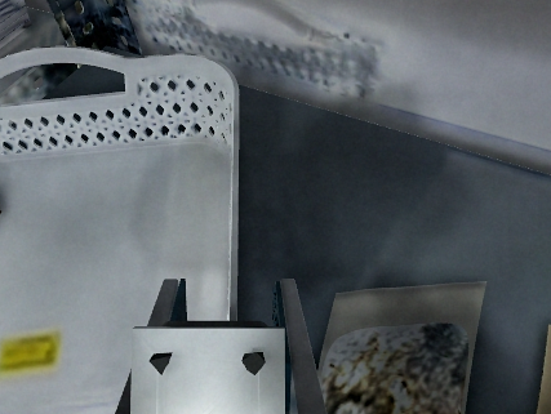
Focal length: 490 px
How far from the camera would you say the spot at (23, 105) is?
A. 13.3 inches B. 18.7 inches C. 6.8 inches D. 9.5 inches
A. 13.3 inches
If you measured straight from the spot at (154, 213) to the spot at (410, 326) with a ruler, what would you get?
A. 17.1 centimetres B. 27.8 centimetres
A. 17.1 centimetres
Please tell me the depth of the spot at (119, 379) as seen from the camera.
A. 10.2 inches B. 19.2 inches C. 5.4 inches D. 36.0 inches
A. 10.2 inches
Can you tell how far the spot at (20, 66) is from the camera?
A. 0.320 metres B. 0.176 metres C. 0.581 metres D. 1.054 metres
A. 0.320 metres
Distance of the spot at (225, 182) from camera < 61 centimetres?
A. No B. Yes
B. Yes
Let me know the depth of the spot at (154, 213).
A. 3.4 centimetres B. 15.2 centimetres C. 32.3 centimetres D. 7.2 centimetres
C. 32.3 centimetres
